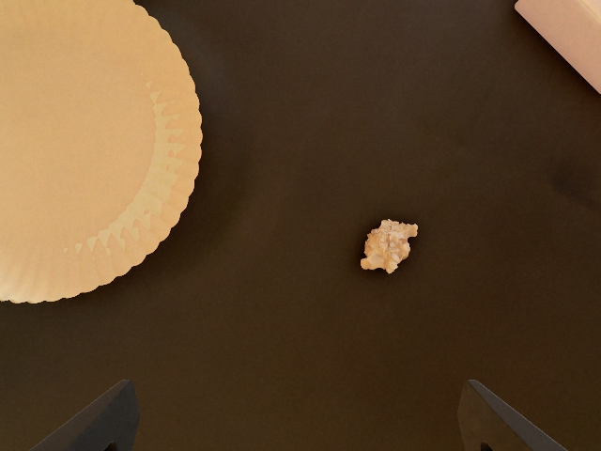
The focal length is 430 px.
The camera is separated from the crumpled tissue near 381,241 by 0.257 m.
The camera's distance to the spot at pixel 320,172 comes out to 0.280 m.
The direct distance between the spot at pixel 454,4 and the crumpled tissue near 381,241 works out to 0.166 m.
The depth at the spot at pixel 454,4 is 0.282 m.
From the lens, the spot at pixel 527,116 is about 0.282 m away.
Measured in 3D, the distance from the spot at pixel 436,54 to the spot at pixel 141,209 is 0.212 m.
